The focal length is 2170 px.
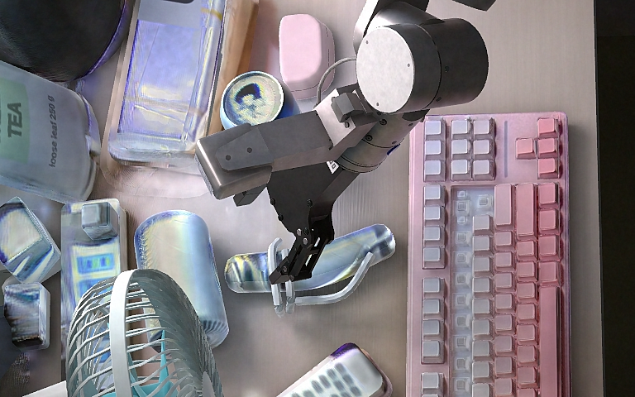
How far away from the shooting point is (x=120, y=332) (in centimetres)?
157.4

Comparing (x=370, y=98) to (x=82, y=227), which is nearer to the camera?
(x=370, y=98)

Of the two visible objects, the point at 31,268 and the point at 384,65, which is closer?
the point at 384,65

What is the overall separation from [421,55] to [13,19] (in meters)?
0.480

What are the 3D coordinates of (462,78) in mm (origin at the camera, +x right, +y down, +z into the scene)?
(110, -90, 1642)

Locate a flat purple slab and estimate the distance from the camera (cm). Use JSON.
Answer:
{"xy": [157, 82], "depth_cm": 198.1}

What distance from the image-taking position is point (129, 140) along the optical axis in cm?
196.5

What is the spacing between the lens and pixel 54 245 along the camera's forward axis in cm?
196.8

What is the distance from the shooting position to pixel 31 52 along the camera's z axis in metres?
1.994

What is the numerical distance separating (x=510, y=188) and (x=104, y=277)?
36.9 centimetres

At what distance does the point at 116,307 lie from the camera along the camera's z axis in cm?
159.2

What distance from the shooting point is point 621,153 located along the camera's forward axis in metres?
2.703

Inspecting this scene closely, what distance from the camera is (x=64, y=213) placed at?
1.965 metres

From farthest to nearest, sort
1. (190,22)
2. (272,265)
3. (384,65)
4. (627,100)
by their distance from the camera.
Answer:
(627,100)
(190,22)
(272,265)
(384,65)

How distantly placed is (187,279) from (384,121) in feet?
0.939

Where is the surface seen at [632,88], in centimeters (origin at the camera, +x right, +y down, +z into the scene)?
(39.6, -13.9, 273.3)

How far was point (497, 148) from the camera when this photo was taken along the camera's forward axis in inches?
74.83

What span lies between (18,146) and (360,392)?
370mm

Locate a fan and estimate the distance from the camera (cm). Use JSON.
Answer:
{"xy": [201, 364], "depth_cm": 164.7}
